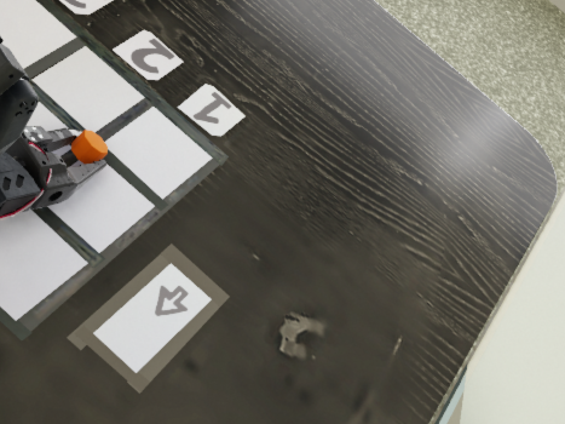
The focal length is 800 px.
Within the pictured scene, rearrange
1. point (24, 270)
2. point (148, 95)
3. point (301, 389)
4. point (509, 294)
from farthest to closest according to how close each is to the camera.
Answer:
1. point (509, 294)
2. point (148, 95)
3. point (301, 389)
4. point (24, 270)

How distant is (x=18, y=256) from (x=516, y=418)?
542 millimetres

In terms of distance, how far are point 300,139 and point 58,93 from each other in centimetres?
28.2

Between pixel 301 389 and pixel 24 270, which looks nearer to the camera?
pixel 24 270

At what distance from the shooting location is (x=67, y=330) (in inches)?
27.60

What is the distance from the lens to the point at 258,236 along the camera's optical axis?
846mm

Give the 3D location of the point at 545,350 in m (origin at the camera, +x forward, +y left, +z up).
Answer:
(0.933, -0.304, -0.161)

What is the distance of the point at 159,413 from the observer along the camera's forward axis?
27.38 inches

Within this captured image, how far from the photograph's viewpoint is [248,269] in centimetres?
81.8

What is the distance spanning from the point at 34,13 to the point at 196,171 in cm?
25.1

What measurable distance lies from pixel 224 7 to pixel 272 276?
0.381 meters

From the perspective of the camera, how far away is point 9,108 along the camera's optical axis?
56.4 centimetres

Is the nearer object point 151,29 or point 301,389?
point 301,389

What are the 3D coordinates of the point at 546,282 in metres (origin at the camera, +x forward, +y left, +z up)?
(0.995, -0.325, -0.088)

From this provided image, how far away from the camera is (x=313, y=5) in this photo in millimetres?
1096

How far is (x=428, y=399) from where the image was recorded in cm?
82.6

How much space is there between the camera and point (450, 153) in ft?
3.448
